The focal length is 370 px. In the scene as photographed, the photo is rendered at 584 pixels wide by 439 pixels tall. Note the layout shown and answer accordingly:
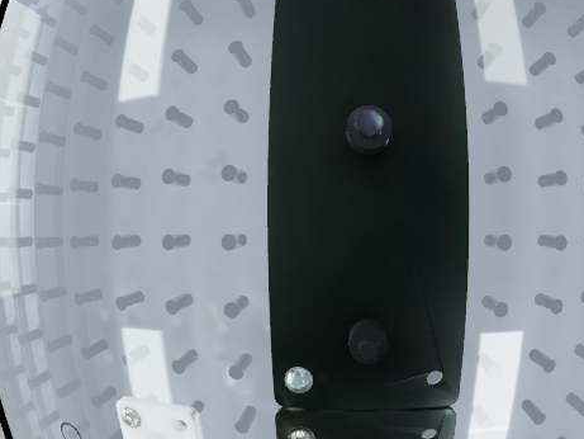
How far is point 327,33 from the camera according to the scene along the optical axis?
0.125 metres

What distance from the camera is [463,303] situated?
11.7 cm

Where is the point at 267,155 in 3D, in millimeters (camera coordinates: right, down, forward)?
(-9, -22, 128)

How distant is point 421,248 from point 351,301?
0.030 m

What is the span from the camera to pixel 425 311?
0.390ft

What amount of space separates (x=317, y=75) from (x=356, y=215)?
0.169 ft

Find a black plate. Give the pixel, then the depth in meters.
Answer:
(379, 203), 0.122 meters

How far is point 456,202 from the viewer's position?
0.117 m

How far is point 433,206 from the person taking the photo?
11.9cm

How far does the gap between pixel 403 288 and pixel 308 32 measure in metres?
0.099

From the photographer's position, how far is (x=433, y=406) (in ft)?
0.386

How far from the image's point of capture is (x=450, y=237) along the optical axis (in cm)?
11.8

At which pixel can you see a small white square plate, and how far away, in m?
[160, 429], 0.134 m

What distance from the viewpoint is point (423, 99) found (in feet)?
0.392

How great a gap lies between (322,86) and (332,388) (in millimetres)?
108

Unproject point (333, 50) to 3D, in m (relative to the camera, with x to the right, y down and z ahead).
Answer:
(0.014, -0.061, 0.125)
